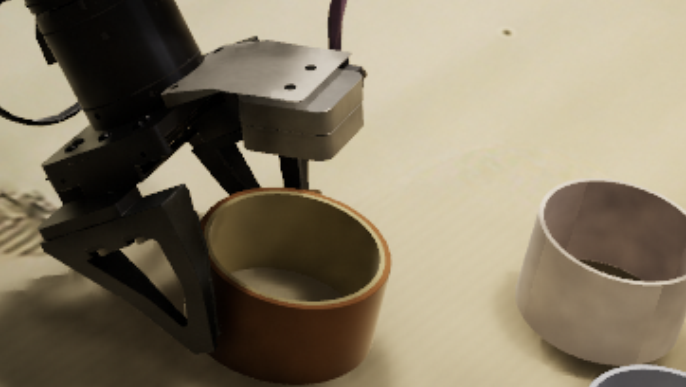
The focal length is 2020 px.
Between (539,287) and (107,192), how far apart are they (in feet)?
0.692

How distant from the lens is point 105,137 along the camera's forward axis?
845 millimetres

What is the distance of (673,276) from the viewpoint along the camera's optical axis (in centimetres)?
96.8

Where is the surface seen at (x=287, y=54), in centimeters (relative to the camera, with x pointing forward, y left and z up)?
(85.5, 2.4, 5.9)

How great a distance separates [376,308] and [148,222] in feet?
0.385

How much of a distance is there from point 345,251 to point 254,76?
120 mm

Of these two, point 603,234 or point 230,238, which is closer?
point 230,238

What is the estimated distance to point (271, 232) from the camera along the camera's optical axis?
0.928 metres

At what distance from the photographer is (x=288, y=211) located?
922 mm

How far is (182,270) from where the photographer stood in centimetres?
83.9

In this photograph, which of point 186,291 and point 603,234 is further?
point 603,234

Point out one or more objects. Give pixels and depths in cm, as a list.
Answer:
- brown tape roll (300, 350): 86.5 cm
- empty tape core (580, 226): 97.8 cm

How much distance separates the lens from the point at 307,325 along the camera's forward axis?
2.813 ft

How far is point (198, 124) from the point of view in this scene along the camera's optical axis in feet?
2.868

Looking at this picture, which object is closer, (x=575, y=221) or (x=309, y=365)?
(x=309, y=365)

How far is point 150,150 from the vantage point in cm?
82.7

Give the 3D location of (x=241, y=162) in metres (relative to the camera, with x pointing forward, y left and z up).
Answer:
(0.948, 0.047, 0.015)
